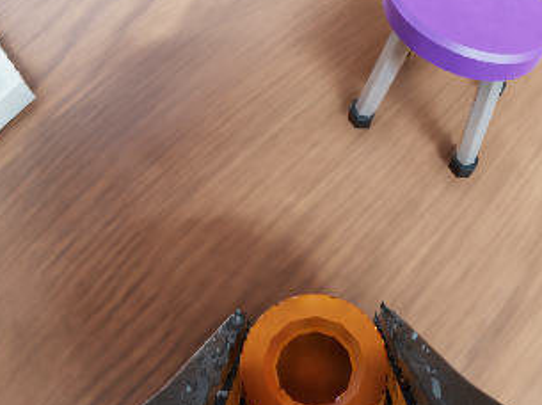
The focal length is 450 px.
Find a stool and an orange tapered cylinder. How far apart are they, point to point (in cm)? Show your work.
Stool: pixel (443, 18), depth ≈ 9.5 cm
Orange tapered cylinder: pixel (327, 384), depth ≈ 7.8 cm
Gap across the image ≈ 8.2 cm
Depth gap = 9.5 - 7.8 = 1.7 cm
Distance = √(gap across the image² + depth gap²) = √(8.2² + 1.7²) = 8.4 cm
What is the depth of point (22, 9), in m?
0.163
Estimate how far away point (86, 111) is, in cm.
14.4
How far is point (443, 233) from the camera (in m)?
0.134
